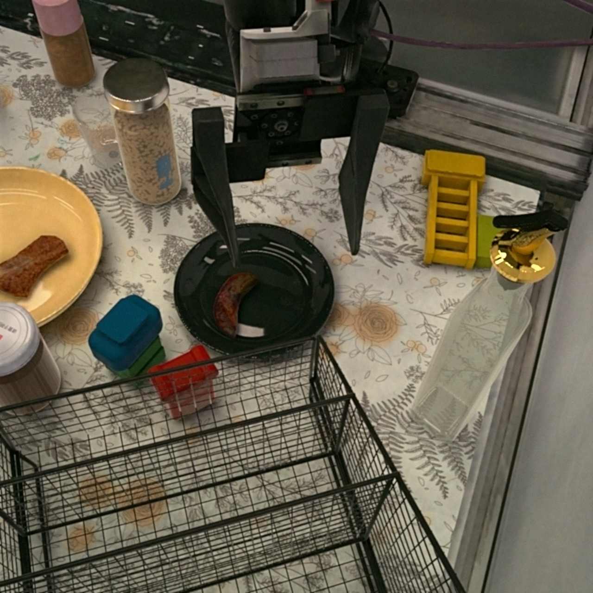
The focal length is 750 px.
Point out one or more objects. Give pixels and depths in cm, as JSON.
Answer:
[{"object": "black wire basket", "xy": [26, 577], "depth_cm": 40.1}, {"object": "yellow toy", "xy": [452, 169], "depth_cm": 79.0}, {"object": "translucent bottle", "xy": [461, 361], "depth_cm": 54.3}]

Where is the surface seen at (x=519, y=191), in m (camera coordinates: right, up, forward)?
(0.241, 0.114, 0.809)

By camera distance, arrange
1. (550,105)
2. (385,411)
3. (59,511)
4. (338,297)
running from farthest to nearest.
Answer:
1. (550,105)
2. (338,297)
3. (385,411)
4. (59,511)

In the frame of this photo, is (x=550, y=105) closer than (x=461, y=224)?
No

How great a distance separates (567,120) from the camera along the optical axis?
875 millimetres

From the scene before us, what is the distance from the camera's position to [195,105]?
2.822 feet

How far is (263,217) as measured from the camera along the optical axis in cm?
77.8

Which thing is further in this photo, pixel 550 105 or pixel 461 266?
pixel 550 105

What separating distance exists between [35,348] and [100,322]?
55 millimetres

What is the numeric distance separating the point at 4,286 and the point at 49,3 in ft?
0.991

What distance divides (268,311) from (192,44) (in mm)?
397

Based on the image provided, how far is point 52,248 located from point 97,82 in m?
0.256

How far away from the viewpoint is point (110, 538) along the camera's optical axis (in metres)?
0.601

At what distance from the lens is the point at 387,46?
93.2 centimetres

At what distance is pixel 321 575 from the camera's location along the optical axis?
592 mm

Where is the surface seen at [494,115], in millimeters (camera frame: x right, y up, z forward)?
(232, 213, 878)

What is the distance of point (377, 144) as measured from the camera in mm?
573

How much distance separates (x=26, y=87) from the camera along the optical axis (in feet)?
2.839
